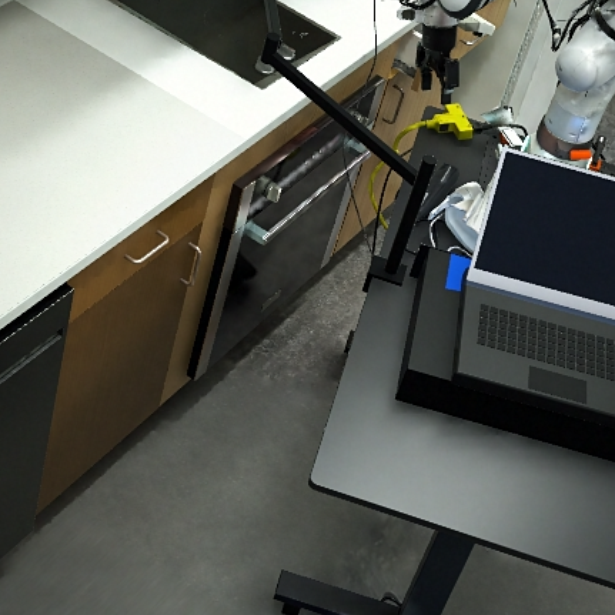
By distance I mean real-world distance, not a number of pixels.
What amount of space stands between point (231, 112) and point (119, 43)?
295 millimetres

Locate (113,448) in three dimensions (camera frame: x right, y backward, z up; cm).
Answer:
(-44.9, -361.3, -32.7)

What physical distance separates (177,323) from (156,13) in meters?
0.667

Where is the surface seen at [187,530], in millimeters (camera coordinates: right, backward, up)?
(-268, -3491, -497)

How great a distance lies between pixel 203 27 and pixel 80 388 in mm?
830

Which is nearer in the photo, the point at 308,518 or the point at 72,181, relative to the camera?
the point at 72,181

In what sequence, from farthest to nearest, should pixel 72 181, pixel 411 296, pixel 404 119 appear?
pixel 404 119
pixel 411 296
pixel 72 181

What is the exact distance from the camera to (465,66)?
4.232m

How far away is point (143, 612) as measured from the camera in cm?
330.6

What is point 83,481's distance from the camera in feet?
11.560

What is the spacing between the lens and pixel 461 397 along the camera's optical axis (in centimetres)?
283.3

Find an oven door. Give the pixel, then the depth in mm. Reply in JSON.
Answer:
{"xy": [243, 267], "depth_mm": 3464}

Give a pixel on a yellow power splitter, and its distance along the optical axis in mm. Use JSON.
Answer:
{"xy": [461, 127], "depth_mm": 3479}

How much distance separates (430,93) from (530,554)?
1714 millimetres

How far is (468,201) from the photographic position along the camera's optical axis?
318.6cm

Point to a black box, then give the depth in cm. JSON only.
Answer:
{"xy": [433, 294], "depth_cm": 297.2}

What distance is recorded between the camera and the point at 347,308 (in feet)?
13.594

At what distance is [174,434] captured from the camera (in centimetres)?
368.7

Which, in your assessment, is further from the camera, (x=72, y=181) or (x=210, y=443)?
(x=210, y=443)

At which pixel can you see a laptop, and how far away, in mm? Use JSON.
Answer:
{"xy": [545, 317], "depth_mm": 2946}

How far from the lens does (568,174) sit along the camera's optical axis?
2.970 m
